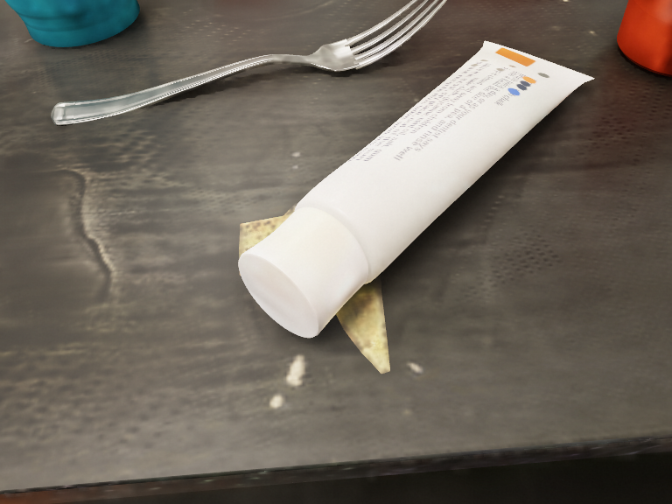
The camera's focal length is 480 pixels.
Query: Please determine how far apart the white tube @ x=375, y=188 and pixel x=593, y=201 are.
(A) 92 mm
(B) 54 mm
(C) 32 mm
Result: (A)
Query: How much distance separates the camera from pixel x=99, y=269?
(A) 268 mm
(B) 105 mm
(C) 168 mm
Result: (C)
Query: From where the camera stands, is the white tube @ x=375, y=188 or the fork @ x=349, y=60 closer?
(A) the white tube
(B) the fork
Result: (A)
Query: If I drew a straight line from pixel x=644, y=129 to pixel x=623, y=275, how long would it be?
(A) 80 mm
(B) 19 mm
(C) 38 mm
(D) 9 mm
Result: (A)
